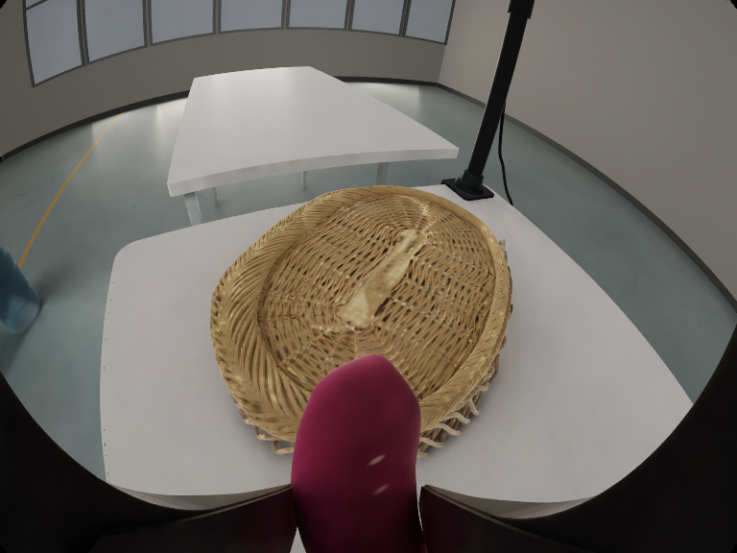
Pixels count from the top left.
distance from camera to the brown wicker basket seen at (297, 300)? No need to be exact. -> Approx. 22 cm.
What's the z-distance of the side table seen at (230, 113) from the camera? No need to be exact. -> Approx. 69 cm.
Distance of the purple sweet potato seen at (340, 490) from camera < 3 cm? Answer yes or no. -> No.
